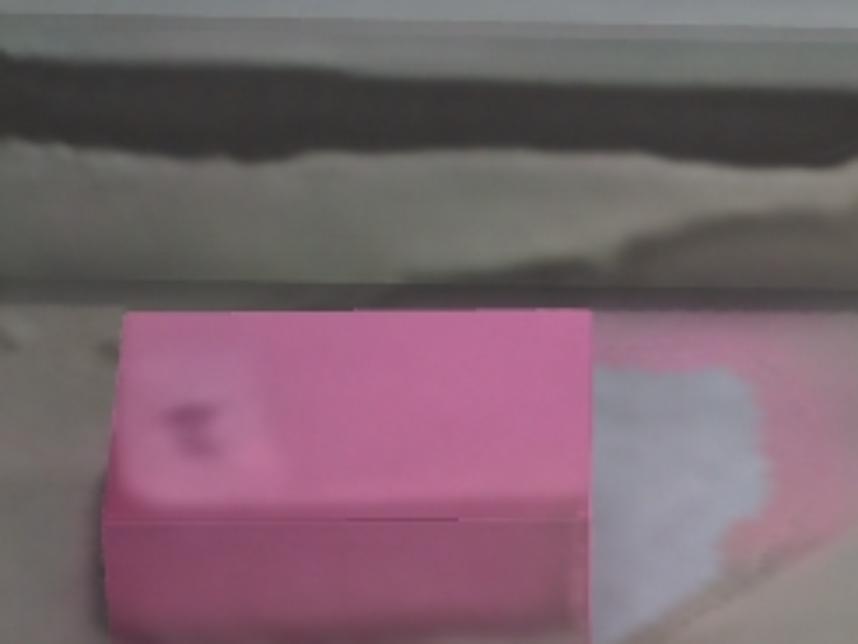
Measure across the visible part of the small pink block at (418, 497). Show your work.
True size ≈ 6.2 cm
Opposite edges: (105, 497), (591, 497)
Size in pixels = 591 − 105 = 486 px
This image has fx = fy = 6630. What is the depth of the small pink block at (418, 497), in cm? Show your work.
Distance from the camera = focal length × true size ÷ size in pixels = 6630 × 6.2 ÷ 486 = 84.6 cm
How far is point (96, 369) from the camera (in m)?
0.90
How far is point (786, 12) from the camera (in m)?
0.91
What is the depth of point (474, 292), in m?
0.92
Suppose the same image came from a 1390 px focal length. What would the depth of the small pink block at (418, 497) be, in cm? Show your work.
Distance from the camera = focal length × true size ÷ size in pixels = 1390 × 6.2 ÷ 486 = 17.7 cm
